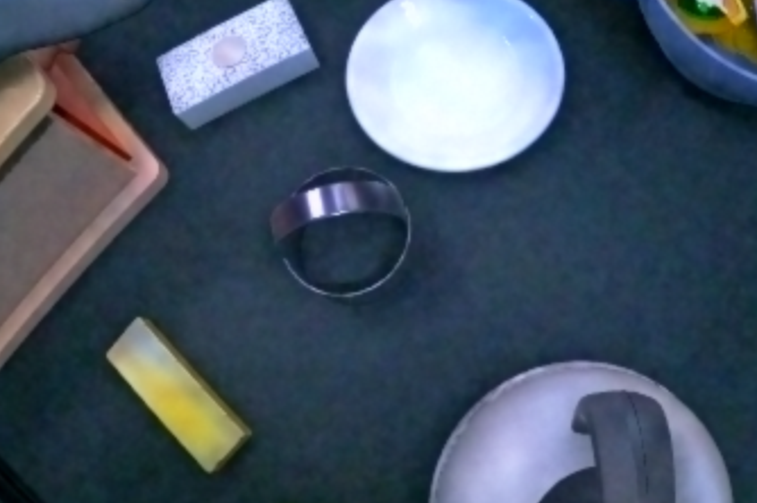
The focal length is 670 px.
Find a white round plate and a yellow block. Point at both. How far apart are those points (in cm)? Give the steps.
White round plate: pixel (470, 55), depth ≈ 29.4 cm
Yellow block: pixel (205, 442), depth ≈ 28.8 cm
Offset in the image plane ≈ 21.5 cm
Depth offset = 29.4 - 28.8 = 0.6 cm
Straight-line distance = sqrt(offset in the image plane^2 + depth offset^2) = sqrt(21.5^2 + 0.6^2) = 21.5 cm
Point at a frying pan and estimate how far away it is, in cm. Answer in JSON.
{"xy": [39, 5], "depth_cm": 16.0}
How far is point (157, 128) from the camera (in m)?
0.31
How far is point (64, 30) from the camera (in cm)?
16.1
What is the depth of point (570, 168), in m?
0.29
